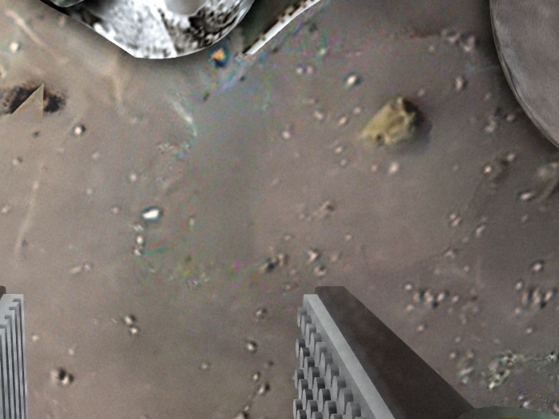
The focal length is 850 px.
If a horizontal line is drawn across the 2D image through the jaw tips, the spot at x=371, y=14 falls above it.
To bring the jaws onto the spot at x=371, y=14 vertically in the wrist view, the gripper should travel 5.6 centimeters up.
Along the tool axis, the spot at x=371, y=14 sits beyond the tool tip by 10.5 centimeters.
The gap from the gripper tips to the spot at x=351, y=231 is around 11.7 centimeters.
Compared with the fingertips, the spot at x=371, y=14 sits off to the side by 5.5 centimeters right.
